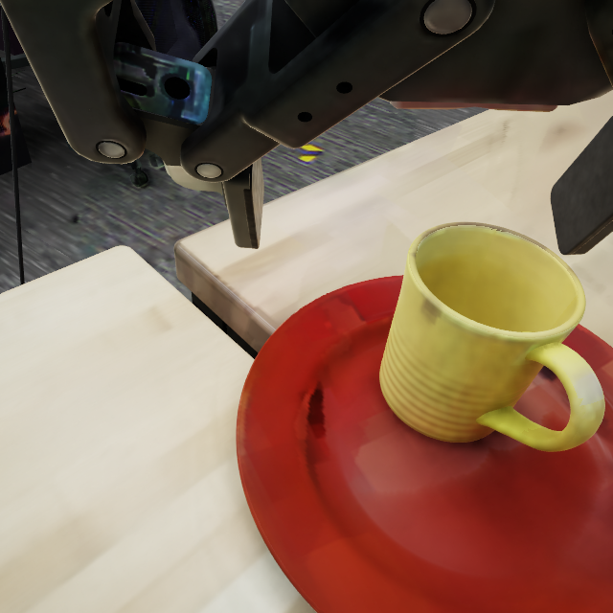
Q: The yellow mug near (477, 362) is how far from the camera?
A: That's 10.1 inches.
Q: Need to know the nearer one: the spot at pixel (325, 570) or the spot at pixel (327, 56).
A: The spot at pixel (327, 56) is closest.
Q: Which is at a greater distance from the camera, the spot at pixel (459, 5) or the spot at pixel (332, 499)?
A: Probably the spot at pixel (332, 499).
Q: what depth is the spot at pixel (494, 257) at
A: 12.3 inches or so.
Q: For this image, is the spot at pixel (161, 443) less than 8 inches away from the camera? (Y/N)
A: N
Q: The spot at pixel (428, 532) — depth?
A: The spot at pixel (428, 532) sits about 10.7 inches away.
